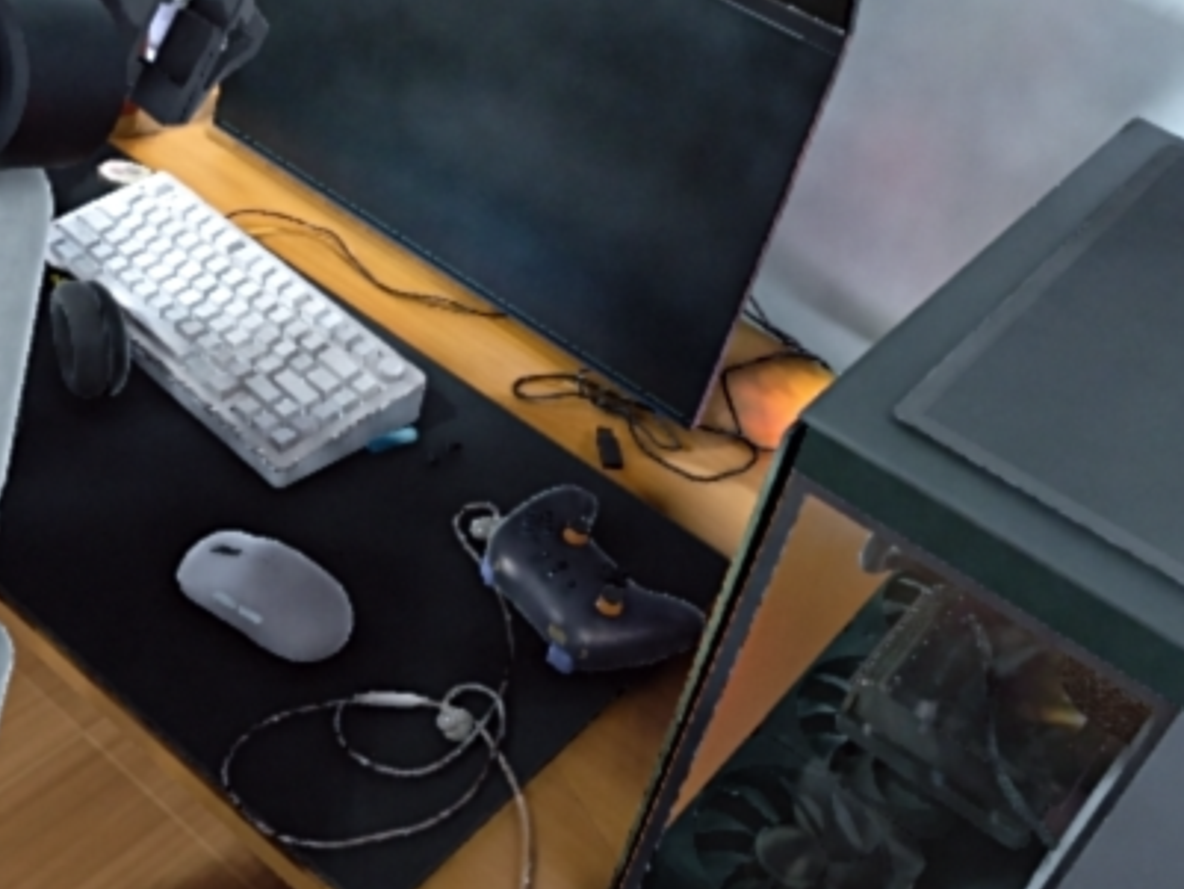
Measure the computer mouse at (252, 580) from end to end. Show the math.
True size ~ 11.6 cm
Edge pixels: (198, 544), (344, 642)
Apparent size = sqrt((344 - 198)**2 + (642 - 544)**2) = 176 px
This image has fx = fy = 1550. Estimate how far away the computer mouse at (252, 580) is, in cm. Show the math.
Depth = focal length * true size / apparent size = 1550 * 11.6 / 176 = 102.2 cm
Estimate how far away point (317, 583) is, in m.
0.962
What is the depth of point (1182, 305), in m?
0.765
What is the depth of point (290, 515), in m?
1.052
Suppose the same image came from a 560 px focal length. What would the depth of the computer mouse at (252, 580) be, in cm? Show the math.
Depth = focal length * true size / apparent size = 560 * 11.6 / 176 = 36.9 cm
